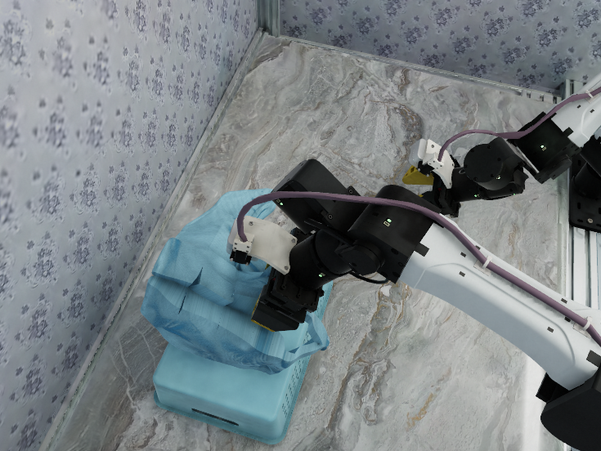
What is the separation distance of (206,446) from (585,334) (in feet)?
1.86

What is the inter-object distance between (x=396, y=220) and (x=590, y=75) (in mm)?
980

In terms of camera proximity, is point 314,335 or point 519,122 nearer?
point 314,335

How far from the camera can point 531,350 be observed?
49.8 centimetres

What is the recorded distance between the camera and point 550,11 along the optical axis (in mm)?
1136

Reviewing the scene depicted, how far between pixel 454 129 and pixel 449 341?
0.48 metres

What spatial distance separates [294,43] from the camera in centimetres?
130.1

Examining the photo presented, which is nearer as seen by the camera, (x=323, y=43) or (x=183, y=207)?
(x=183, y=207)

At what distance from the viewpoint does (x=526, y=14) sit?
1.16m

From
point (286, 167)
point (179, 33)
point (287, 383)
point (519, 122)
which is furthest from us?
point (519, 122)

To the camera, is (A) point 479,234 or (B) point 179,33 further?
(A) point 479,234

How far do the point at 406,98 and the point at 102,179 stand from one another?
69.5cm

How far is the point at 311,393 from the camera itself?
0.87m

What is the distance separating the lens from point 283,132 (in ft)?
3.77

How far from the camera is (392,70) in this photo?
4.130 feet

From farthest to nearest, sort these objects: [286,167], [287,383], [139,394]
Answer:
[286,167]
[139,394]
[287,383]

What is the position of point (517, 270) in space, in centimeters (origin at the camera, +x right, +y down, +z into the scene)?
(19.8, 4.1, 50.1)

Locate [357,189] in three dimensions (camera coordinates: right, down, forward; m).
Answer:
(0.112, -0.070, 1.076)

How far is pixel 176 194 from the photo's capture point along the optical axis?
3.505ft

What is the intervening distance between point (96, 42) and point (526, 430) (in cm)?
82.6

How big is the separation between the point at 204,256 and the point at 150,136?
314 millimetres

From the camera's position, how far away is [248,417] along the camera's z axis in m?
0.78

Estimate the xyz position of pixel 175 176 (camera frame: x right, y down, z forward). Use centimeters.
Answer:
(-24.4, -9.7, 108.0)
